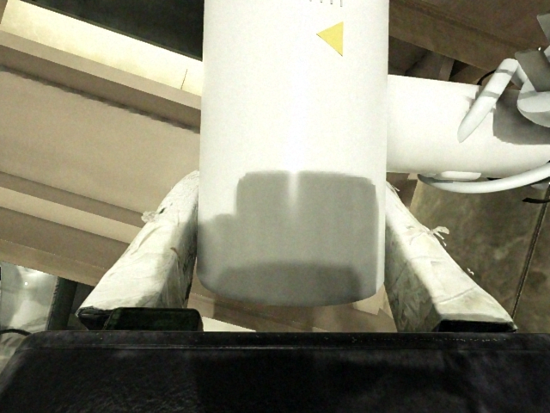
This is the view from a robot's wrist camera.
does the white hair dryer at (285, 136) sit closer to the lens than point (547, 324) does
yes
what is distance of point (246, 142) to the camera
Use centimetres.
Approximately 7.7 cm.
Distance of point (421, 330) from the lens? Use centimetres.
7.4 cm, roughly.
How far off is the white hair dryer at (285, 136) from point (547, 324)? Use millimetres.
My estimate is 347 mm.
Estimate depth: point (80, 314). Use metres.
That's 0.063 m.
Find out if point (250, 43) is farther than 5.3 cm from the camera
yes
